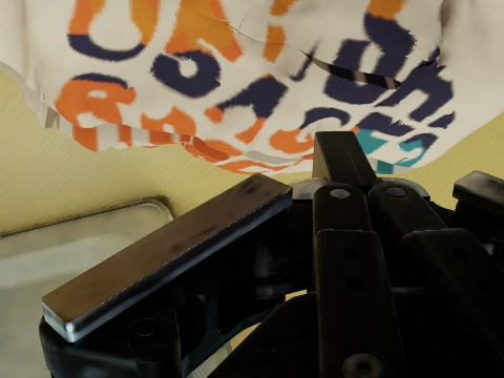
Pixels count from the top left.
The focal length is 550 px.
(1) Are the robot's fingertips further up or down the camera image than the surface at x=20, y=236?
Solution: Up.
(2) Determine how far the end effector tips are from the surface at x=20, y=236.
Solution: 0.280 m.
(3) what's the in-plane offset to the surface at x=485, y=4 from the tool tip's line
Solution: Right 0.054 m / up 0.040 m.
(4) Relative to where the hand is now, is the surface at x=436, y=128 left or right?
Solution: Right.
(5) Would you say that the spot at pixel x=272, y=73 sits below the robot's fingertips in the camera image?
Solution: No.
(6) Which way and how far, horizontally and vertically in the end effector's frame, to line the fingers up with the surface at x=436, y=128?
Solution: Right 0.058 m / down 0.018 m.
